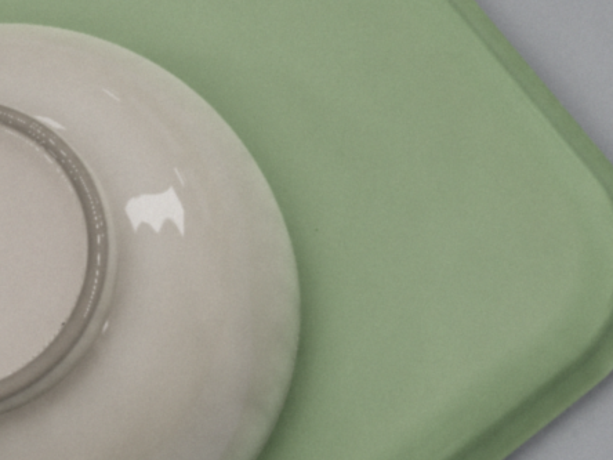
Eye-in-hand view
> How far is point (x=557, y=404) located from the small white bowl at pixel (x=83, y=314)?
Roughly 11.6 cm.
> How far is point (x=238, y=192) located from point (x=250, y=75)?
Roughly 5.3 cm.
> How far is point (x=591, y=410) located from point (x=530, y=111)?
Roughly 6.6 cm.
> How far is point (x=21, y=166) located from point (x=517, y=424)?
Roughly 12.2 cm.
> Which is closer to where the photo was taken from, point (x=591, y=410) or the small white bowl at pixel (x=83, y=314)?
The small white bowl at pixel (x=83, y=314).
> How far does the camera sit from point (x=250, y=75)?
Roughly 32.3 cm.
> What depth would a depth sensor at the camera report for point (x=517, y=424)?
Roughly 31.3 cm.
